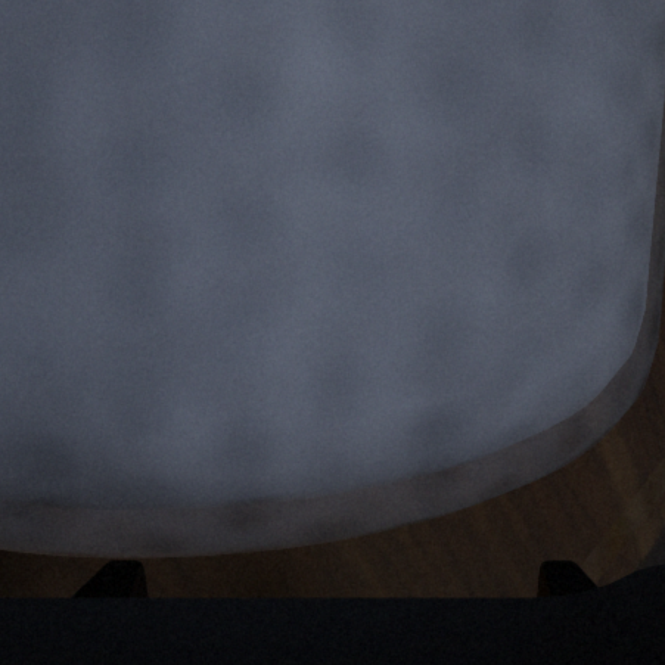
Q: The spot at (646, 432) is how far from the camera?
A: 35.9 cm
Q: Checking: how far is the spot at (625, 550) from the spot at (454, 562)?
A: 9.7 cm
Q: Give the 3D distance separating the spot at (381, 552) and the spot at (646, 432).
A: 13.1 cm
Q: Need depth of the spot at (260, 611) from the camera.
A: 2.1 cm
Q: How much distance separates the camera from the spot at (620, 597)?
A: 2.2 cm
